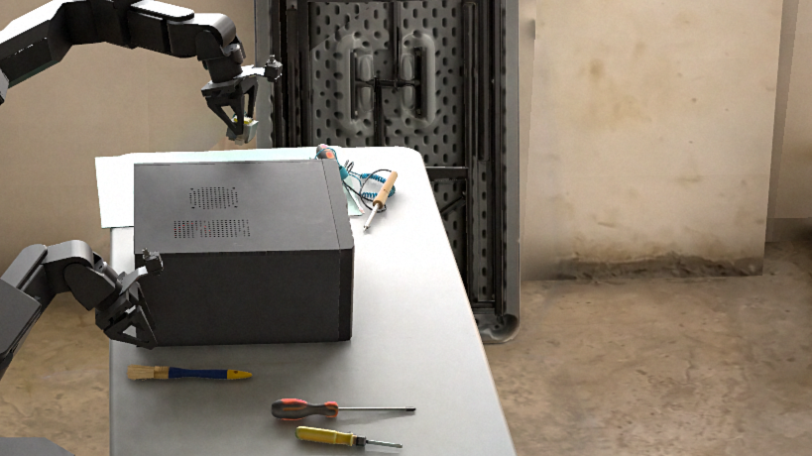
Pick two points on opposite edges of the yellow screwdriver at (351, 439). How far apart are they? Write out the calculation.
Real size ≈ 16.5 cm
Edge pixels: (294, 431), (402, 447)
Apparent size = √((402 − 294)² + (447 − 431)²) = 109 px
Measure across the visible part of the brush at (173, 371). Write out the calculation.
Real size ≈ 19.2 cm
Edge pixels: (127, 371), (247, 371)
Apparent size = 247 − 127 = 120 px
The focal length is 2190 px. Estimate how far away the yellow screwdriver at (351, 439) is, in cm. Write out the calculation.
Depth = focal length × real size / apparent size = 2190 × 16.5 / 109 = 331.5 cm
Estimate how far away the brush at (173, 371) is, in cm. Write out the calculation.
Depth = focal length × real size / apparent size = 2190 × 19.2 / 120 = 350.4 cm
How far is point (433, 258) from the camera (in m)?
3.878
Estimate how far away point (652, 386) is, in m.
4.883
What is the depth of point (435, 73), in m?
4.960
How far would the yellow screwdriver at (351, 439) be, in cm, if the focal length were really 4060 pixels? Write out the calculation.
Depth = focal length × real size / apparent size = 4060 × 16.5 / 109 = 614.6 cm
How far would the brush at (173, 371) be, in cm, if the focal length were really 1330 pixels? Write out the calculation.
Depth = focal length × real size / apparent size = 1330 × 19.2 / 120 = 212.8 cm
